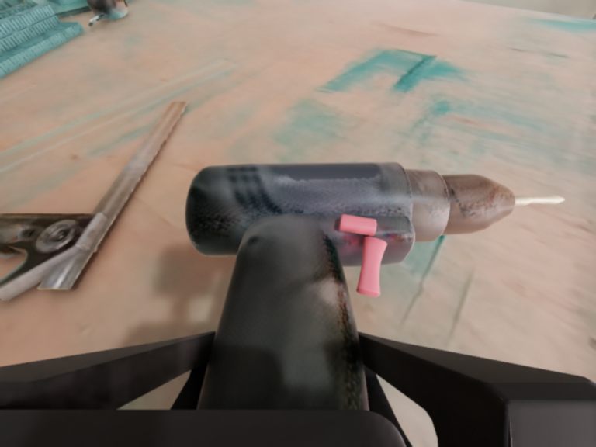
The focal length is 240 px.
The cordless drill located at x=298, y=318 lies at a distance from the narrow teal grooved strip located at x=16, y=23 of about 83 centimetres.
Of the combination square located at x=73, y=247 and the cordless drill located at x=298, y=318, the camera is farther from the combination square.
From where the picture was taken, the spot at x=488, y=235 is about 22 centimetres away.
The z-distance from the camera to the narrow teal grooved strip located at x=16, y=23 is 48 centimetres.
Between the combination square located at x=73, y=247 and the wide teal grooved panel located at x=12, y=59, the distance is 54 centimetres.
